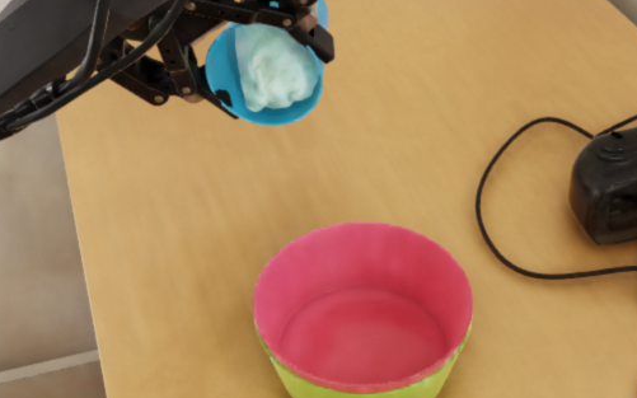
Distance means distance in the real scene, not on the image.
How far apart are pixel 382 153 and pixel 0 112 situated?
0.295m

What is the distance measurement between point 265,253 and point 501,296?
15.3 cm

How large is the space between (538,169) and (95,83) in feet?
1.182

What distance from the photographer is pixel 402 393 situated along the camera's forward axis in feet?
1.538

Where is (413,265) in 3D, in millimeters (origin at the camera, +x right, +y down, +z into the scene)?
(56, 39, 547)

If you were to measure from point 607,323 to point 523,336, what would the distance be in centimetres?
5.1

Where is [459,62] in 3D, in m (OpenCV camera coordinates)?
(0.115, -0.111, 0.756)

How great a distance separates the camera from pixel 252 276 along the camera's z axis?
58.8cm

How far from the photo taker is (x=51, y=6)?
0.429 m

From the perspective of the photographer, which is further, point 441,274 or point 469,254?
point 469,254

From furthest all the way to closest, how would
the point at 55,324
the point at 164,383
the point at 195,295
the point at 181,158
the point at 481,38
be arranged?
the point at 55,324
the point at 481,38
the point at 181,158
the point at 195,295
the point at 164,383

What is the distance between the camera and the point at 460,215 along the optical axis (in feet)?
2.040

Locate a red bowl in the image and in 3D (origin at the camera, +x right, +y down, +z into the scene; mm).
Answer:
(359, 327), at (24, 75, 543)

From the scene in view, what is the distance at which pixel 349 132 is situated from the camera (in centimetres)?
69.3

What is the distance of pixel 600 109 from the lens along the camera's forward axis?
702mm

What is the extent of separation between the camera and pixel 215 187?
2.142ft

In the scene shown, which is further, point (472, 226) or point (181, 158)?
point (181, 158)

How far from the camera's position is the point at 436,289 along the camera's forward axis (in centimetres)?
54.0
